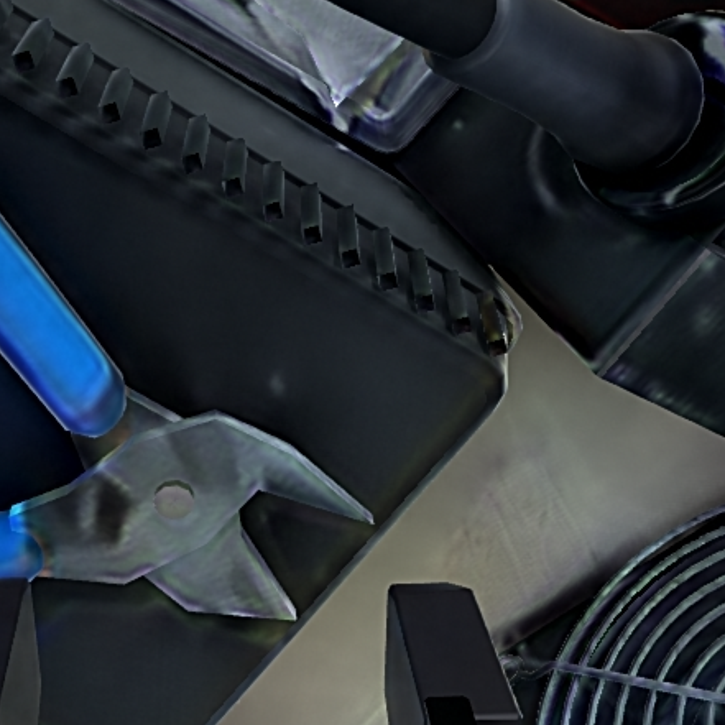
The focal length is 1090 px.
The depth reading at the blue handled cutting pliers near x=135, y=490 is 6.3 inches.
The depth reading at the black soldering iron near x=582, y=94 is 6.3 inches.
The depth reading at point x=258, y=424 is 6.5 inches.
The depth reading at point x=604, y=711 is 11.6 inches.
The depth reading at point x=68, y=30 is 6.4 inches.
